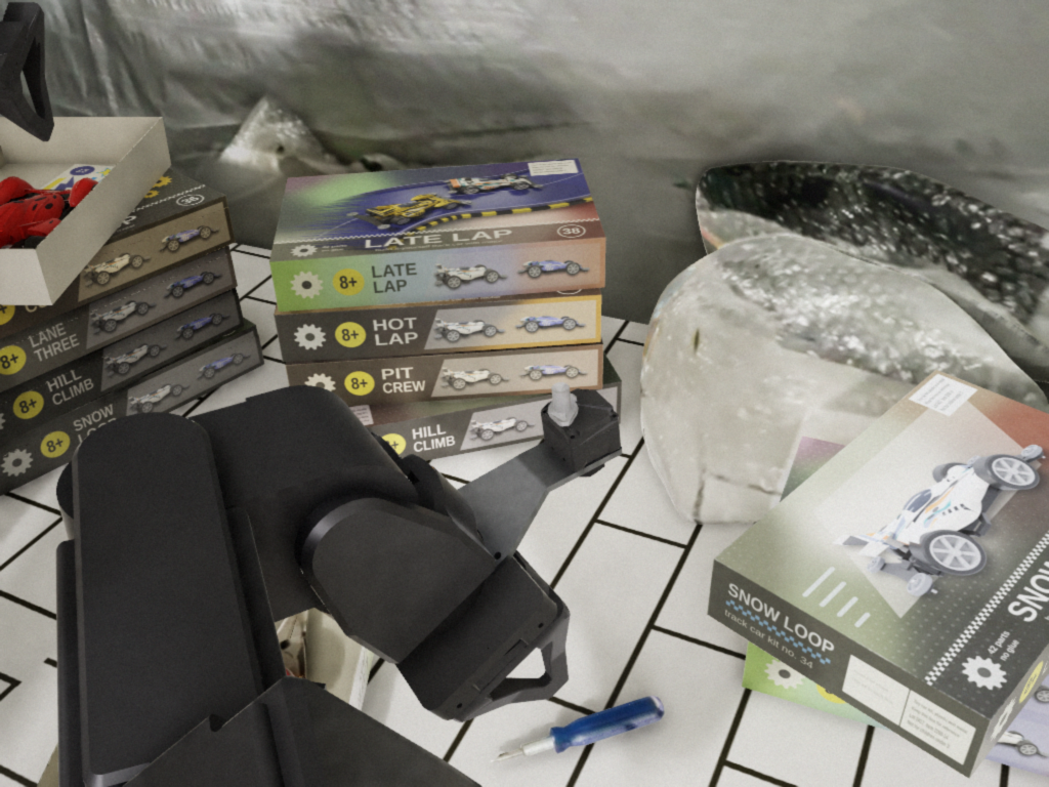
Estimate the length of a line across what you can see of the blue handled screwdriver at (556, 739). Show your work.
Real span ≈ 9.9 cm
Edge pixels: (490, 761), (663, 705)
Apparent span = √((663 − 490)² + (761 − 705)²) = 182 px
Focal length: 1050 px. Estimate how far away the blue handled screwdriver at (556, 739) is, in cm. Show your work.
Depth = focal length × real span ÷ apparent span = 1050 × 9.9 ÷ 182 = 57.1 cm
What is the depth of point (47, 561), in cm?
70.2
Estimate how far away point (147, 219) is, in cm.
75.0
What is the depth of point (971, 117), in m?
0.778
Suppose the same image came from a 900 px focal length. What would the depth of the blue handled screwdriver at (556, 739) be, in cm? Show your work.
Depth = focal length × real span ÷ apparent span = 900 × 9.9 ÷ 182 = 49.0 cm
